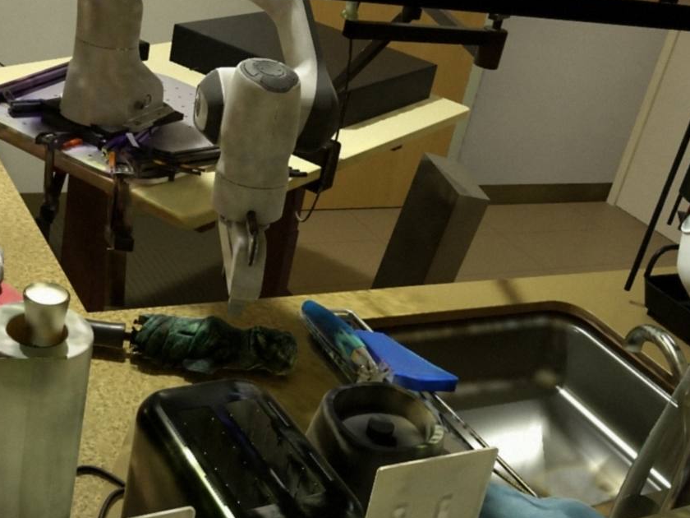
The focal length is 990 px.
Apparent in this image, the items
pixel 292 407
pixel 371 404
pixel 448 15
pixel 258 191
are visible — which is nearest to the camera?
pixel 371 404

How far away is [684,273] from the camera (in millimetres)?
1605

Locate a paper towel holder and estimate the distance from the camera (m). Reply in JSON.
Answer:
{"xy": [43, 321], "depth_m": 0.715}

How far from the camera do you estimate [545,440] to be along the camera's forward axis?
1.584 m

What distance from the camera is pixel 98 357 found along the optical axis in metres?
1.242

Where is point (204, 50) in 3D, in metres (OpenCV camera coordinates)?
(-0.319, -0.475, 2.259)

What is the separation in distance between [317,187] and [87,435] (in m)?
0.926

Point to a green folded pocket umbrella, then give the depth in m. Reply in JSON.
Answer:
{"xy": [207, 345], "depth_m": 1.243}

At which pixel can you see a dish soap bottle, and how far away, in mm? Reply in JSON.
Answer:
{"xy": [682, 418], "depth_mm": 1076}

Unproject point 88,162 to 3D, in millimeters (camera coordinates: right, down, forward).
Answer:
(-435, -164, 1672)

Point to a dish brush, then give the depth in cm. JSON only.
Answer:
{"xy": [369, 372], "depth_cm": 129.2}

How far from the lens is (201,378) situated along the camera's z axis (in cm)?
125.0

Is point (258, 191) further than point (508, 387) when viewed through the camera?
No

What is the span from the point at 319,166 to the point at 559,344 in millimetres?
567

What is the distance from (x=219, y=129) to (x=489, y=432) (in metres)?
0.695

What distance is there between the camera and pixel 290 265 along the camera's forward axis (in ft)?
8.382

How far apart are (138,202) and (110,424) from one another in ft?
1.898

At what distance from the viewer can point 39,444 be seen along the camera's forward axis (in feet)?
2.408

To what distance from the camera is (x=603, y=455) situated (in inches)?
62.22

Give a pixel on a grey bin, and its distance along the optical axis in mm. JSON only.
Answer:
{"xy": [450, 219], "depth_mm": 2747}

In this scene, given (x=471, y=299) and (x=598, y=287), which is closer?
(x=471, y=299)

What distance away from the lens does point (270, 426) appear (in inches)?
36.43
